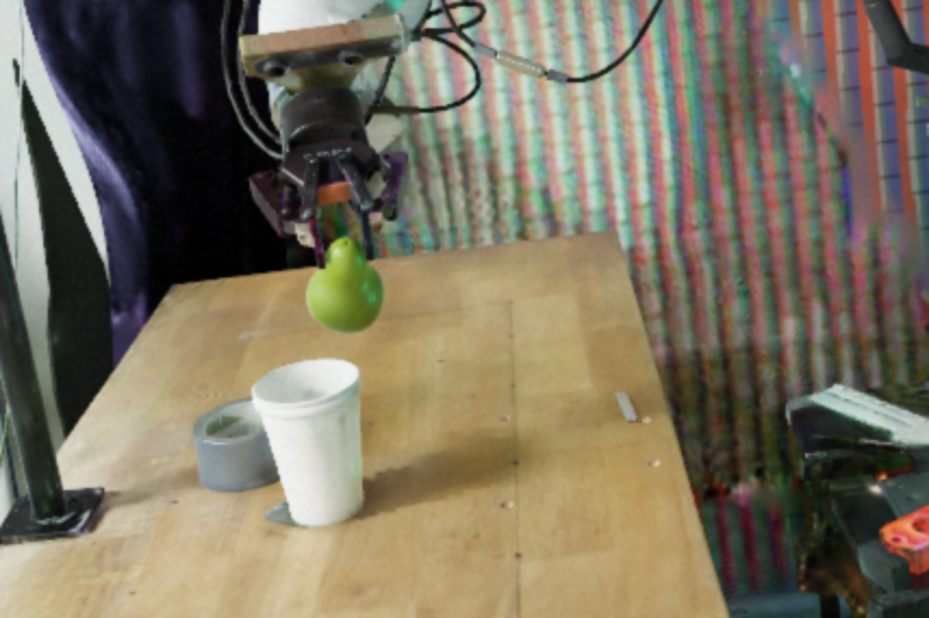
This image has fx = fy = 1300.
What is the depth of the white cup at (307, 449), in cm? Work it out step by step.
Real size: about 13.6 cm
Opposite edges: (307, 360), (307, 524)
Apparent size = 524 - 360 = 164 px
Distance from the camera = focal length * real size / apparent size = 1300 * 13.6 / 164 = 107.8 cm
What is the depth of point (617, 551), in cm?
98.4
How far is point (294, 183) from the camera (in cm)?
111.1
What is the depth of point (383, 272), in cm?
168.3
